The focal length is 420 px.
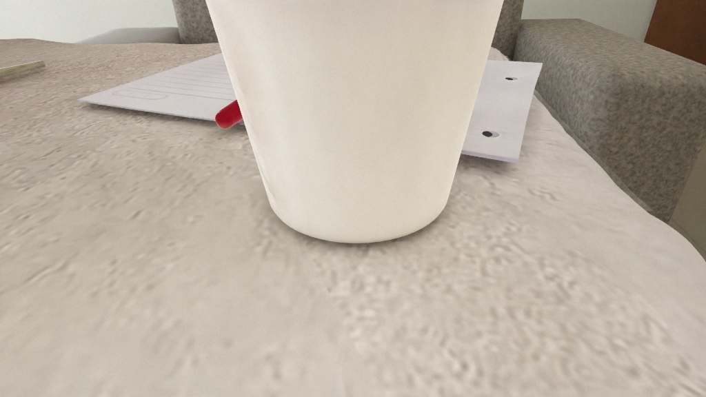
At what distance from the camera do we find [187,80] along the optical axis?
0.225 m

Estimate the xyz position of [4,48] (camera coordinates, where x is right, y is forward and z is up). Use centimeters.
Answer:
(-26.6, 32.3, 11.5)

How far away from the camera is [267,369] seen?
76 millimetres

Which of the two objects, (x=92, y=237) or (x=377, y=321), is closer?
(x=377, y=321)

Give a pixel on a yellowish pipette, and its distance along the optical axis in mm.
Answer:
[25,67], 254 mm

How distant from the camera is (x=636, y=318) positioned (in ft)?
0.284

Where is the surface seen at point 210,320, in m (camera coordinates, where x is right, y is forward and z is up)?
(-0.029, 0.086, -0.025)

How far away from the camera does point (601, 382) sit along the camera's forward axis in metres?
0.073

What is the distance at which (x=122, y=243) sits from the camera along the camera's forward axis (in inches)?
4.27

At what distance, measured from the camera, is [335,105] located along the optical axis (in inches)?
3.18

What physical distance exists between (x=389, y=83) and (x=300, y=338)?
0.051 metres

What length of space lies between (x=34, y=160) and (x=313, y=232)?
0.384 ft

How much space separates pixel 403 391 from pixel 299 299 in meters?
0.030

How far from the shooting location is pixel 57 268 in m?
0.101

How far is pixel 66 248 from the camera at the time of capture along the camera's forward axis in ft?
0.352

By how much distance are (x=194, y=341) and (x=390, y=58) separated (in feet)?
0.212

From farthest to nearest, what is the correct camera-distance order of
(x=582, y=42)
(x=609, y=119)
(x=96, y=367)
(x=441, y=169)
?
(x=582, y=42), (x=609, y=119), (x=441, y=169), (x=96, y=367)

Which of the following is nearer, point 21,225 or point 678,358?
point 678,358
